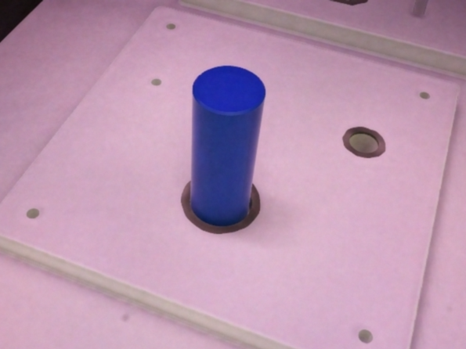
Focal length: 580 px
Prompt: To pick up the short blue cylinder at column 218, row 150, how wide is it across?
Response: ~16 millimeters

